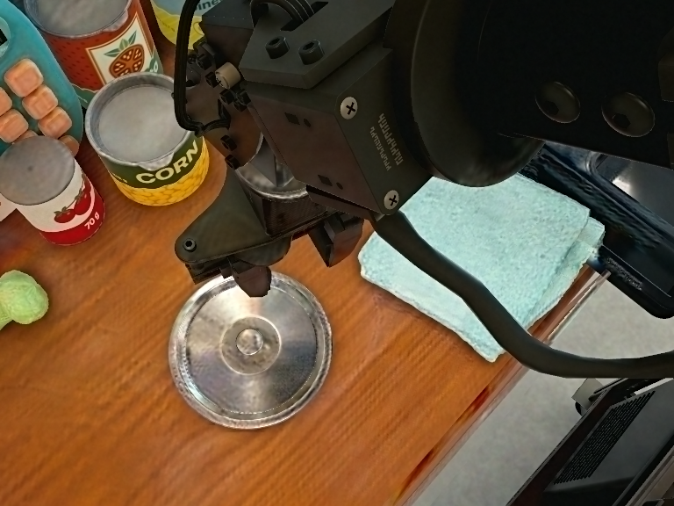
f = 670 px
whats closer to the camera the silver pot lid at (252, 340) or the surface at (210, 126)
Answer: The surface at (210, 126)
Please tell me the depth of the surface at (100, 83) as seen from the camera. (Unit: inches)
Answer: 17.2in
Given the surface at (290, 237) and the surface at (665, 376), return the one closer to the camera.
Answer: The surface at (665, 376)
